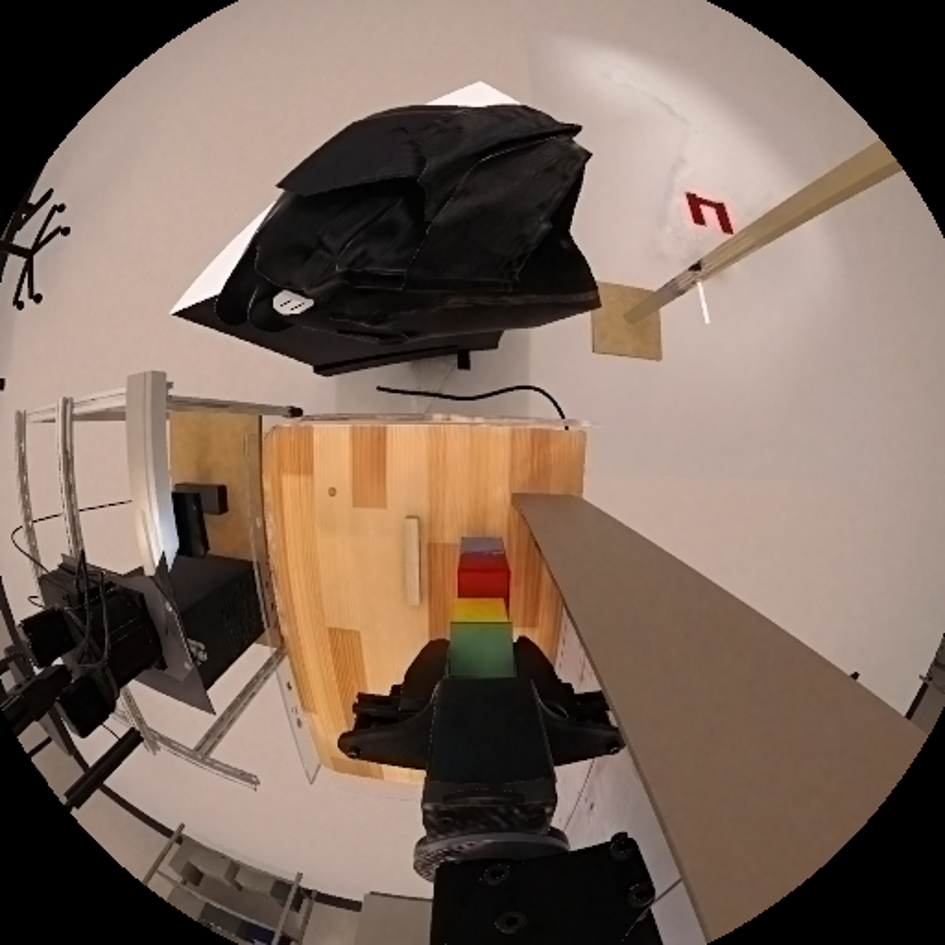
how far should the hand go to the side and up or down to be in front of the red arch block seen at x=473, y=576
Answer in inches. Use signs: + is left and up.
(0.1, 1.1)

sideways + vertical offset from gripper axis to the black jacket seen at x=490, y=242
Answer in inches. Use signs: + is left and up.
(-0.3, 9.5)

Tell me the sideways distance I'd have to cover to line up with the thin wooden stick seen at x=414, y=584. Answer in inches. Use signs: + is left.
1.9

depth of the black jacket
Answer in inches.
8.5

